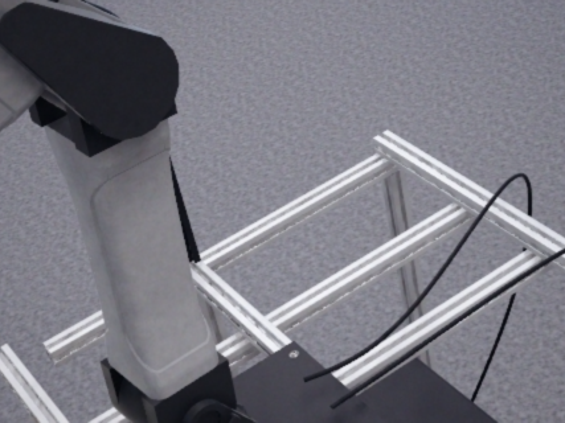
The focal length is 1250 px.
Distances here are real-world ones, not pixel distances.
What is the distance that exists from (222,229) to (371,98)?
0.470m

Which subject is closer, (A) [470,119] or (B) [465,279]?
(B) [465,279]

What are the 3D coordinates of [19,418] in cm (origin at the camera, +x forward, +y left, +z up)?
(200.8, 42.4, -33.3)

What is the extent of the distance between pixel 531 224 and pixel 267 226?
0.265 m

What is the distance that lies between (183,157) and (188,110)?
0.177 meters

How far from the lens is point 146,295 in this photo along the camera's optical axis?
2.580 ft

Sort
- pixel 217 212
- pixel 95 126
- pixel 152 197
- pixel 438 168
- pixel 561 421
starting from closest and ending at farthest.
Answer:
1. pixel 95 126
2. pixel 152 197
3. pixel 438 168
4. pixel 561 421
5. pixel 217 212

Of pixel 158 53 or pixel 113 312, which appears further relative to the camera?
pixel 113 312

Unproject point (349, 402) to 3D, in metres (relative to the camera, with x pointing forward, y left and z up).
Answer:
(1.011, -0.055, -0.155)

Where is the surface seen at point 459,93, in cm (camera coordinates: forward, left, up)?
(251.2, -35.7, 23.9)

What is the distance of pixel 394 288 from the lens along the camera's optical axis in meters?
2.084

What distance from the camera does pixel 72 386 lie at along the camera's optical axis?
80.47 inches

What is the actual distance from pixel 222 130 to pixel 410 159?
1.334m

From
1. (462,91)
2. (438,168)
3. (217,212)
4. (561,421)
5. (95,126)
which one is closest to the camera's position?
(95,126)

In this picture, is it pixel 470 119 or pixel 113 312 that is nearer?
pixel 113 312

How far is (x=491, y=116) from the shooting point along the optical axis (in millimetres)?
2426

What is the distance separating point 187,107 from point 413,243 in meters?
1.531

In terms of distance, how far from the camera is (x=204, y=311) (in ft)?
4.100

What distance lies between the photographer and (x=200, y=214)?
235.2 centimetres

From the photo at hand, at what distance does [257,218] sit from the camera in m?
2.309

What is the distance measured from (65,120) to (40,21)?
0.115 m

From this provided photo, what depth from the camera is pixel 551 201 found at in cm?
218.8

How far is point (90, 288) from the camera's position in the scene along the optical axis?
88.10 inches
